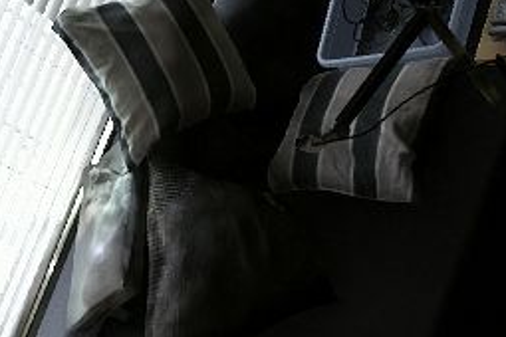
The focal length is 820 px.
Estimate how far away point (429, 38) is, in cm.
222.7
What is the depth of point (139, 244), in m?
2.21
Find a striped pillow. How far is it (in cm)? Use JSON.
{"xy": [137, 42], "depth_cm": 209.1}
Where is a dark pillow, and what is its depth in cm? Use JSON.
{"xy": [197, 223], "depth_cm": 208.0}
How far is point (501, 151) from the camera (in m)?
2.00
